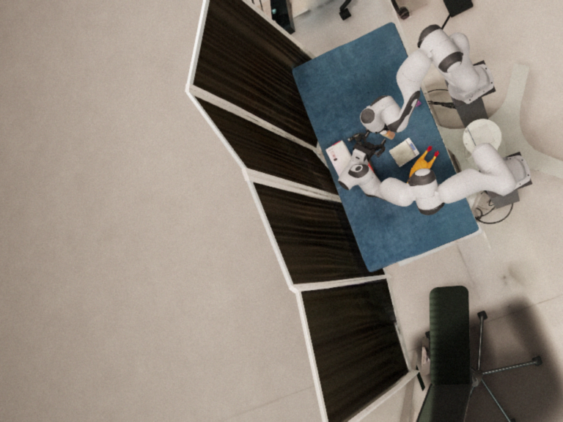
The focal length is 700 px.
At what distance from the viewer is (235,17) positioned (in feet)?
10.582

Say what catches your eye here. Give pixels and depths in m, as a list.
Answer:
- digital scale (399, 154): 3.640 m
- yellow rubber chicken (423, 163): 3.552 m
- office chair (447, 332): 3.764 m

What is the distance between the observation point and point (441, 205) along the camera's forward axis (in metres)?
3.136

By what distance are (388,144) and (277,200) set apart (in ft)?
2.991

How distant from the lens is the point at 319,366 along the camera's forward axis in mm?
2748

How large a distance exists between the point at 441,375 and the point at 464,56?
1704 millimetres

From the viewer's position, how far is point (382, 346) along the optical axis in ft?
12.079

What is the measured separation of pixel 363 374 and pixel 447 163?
1.146m

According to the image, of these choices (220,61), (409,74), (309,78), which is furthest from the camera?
(309,78)

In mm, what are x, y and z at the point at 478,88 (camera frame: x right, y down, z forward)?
(971, -605, 3474)

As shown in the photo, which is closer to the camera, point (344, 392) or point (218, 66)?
point (344, 392)

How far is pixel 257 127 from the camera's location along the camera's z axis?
11.748ft

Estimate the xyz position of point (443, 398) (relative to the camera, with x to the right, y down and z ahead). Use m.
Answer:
(0.816, 0.950, 3.558)

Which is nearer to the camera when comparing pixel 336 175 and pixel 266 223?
pixel 266 223

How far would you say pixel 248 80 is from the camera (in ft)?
11.341

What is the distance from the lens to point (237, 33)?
10.710 feet

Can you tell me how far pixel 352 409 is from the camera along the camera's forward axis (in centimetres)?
298.2
